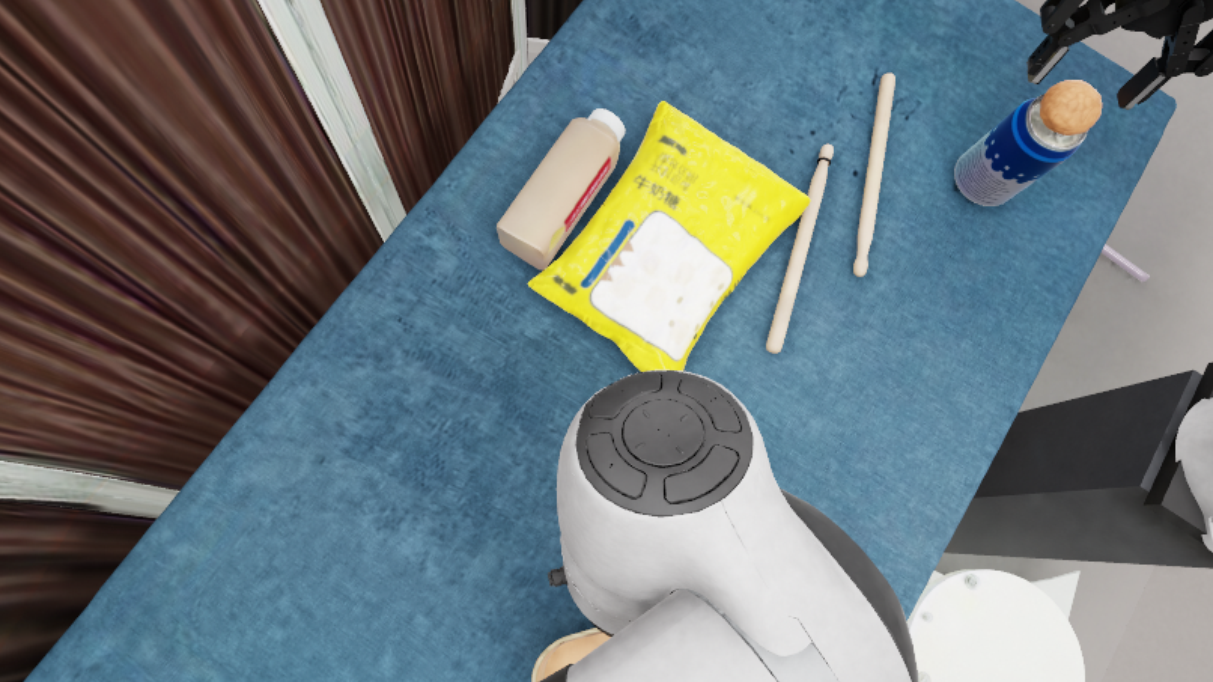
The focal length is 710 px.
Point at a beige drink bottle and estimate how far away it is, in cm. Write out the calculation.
Position in the image: (522, 222)
Edge pixels: (516, 254), (604, 124)
Size in the image = sqrt((604 - 516)**2 + (254 - 124)**2) = 157 px
Actual size ~ 15.1 cm
Depth = focal length * actual size / size in the image = 710 * 15.1 / 157 = 68.3 cm
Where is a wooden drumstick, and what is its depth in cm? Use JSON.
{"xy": [795, 276], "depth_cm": 69.6}
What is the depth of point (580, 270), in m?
0.646
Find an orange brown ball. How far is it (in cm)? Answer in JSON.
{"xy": [1063, 116], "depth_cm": 61.0}
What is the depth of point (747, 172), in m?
0.682
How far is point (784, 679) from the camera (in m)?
0.255
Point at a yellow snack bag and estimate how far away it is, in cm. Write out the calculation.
Position in the image: (671, 213)
Edge pixels: (601, 335), (737, 149)
Size in the image = sqrt((737 - 601)**2 + (335 - 149)**2) = 230 px
Actual size ~ 22.5 cm
Depth = focal length * actual size / size in the image = 710 * 22.5 / 230 = 69.5 cm
